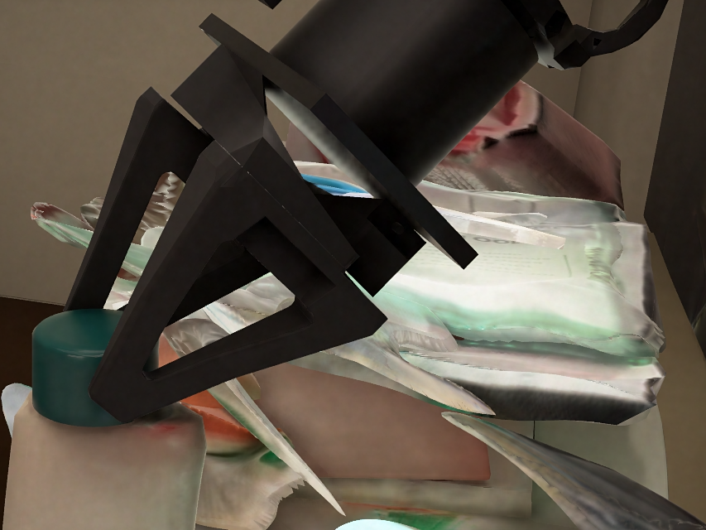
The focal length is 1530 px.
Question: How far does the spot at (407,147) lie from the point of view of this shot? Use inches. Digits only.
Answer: 16.5

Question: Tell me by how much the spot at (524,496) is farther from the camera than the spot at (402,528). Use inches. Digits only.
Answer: 8.6

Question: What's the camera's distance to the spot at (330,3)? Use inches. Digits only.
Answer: 16.6

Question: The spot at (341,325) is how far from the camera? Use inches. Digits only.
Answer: 16.4

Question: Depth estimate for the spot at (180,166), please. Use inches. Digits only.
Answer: 17.6

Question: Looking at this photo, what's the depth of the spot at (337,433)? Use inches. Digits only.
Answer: 24.1

